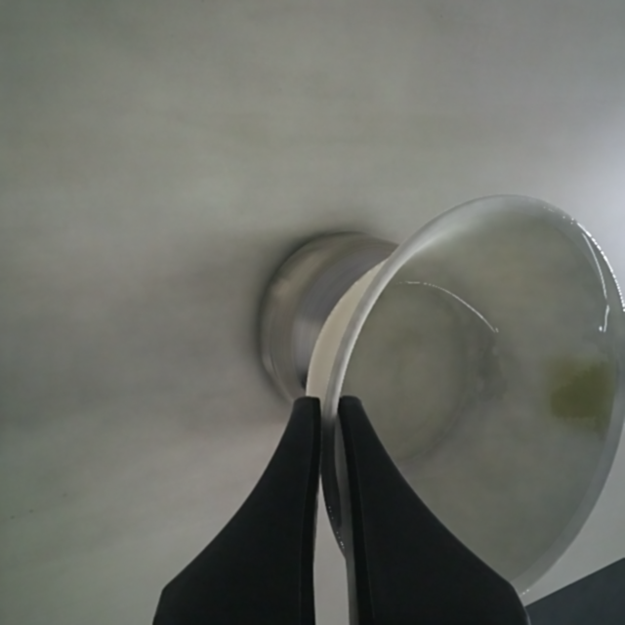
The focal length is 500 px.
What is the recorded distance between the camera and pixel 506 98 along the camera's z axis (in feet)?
1.274

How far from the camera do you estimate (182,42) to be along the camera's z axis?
0.938 feet

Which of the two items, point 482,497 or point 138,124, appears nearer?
point 482,497

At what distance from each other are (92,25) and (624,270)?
488 millimetres

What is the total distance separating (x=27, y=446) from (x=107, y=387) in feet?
0.179

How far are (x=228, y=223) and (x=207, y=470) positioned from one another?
0.167 meters

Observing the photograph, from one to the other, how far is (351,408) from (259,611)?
0.060m

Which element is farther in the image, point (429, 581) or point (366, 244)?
point (366, 244)

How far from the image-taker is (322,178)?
337mm

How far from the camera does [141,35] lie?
277 mm

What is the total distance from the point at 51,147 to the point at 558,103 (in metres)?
0.383

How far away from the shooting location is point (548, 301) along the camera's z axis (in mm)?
181

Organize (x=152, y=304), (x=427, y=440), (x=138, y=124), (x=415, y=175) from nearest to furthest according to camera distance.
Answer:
1. (x=427, y=440)
2. (x=138, y=124)
3. (x=152, y=304)
4. (x=415, y=175)

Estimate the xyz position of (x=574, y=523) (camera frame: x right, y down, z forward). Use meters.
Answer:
(0.091, 0.073, 0.172)

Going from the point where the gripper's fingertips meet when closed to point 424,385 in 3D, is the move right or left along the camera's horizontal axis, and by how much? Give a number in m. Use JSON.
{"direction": "right", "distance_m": 0.041}

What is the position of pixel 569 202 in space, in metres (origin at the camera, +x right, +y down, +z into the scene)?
(0.227, -0.097, 0.437)

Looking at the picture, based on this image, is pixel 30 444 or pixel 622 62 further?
pixel 622 62

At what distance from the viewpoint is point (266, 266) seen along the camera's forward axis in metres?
0.331

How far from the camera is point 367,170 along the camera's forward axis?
350mm

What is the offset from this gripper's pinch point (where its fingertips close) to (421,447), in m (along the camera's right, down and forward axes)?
(0.040, 0.025, 0.066)

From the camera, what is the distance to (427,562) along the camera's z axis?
7.6cm

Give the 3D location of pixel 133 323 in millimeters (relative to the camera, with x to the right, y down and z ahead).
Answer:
(-109, 7, 302)

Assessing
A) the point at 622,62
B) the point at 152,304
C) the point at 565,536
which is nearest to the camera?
the point at 565,536

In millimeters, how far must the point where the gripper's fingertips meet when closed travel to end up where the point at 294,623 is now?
70

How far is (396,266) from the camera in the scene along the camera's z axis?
12.2 centimetres

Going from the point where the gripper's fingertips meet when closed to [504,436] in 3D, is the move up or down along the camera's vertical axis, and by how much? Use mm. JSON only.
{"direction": "down", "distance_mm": 21}

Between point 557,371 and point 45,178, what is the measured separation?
269mm
